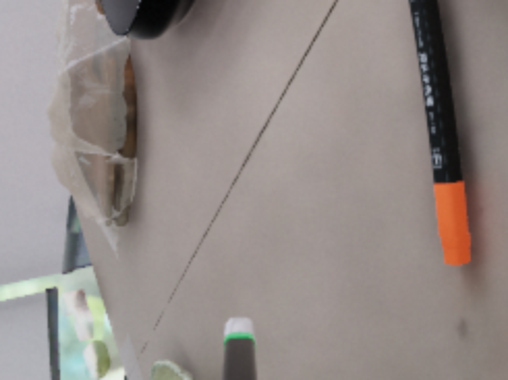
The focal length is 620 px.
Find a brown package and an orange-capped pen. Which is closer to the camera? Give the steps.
Brown package: at (88, 140), depth: about 56.0 cm
Orange-capped pen: at (430, 40), depth: about 21.9 cm
Compare the depths: 21.9 < 56.0
Closer: orange-capped pen
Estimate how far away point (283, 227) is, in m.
0.37
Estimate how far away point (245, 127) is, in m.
0.39
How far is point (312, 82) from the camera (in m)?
0.32
